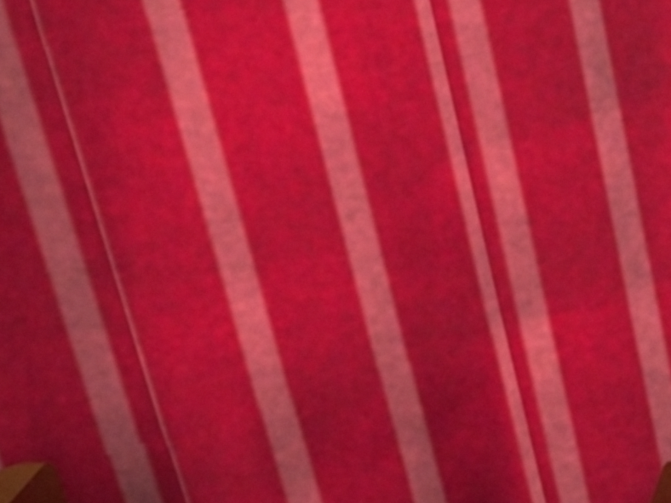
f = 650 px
What's the distance from my viewpoint to the point at column 596, row 404?
[1] 219 millimetres
[2] 330 millimetres
[3] 97 millimetres
[4] 146 millimetres

[4]

Report the depth value at the point at column 486, row 127.
[1] 17 millimetres
[2] 136 millimetres
[3] 67 millimetres
[4] 34 millimetres

[2]

What is the depth value of the point at column 477, row 215?
[1] 138 millimetres
[2] 239 millimetres

[1]

I want to know how far the point at column 227, row 272 is from the camera.
[1] 130 millimetres
[2] 80 millimetres
[3] 31 millimetres
[4] 50 millimetres

[1]

How far do you reckon the point at column 496, row 174 is from the point at column 227, row 272?
[1] 116 millimetres
[2] 31 millimetres
[3] 16 millimetres
[4] 60 millimetres

[4]

How far is the point at column 596, row 404 from the point at column 477, row 215?
[1] 52 millimetres
[2] 151 millimetres
[3] 88 millimetres

[1]

Estimate, in the real 3D scene, the distance from the point at column 375, row 112 to the point at column 267, row 265.
[1] 81 millimetres
[2] 38 millimetres

[2]

Tell me the distance from the viewpoint to the point at column 267, row 265.
[1] 66 millimetres
[2] 131 millimetres
[3] 264 millimetres
[4] 33 millimetres

[2]

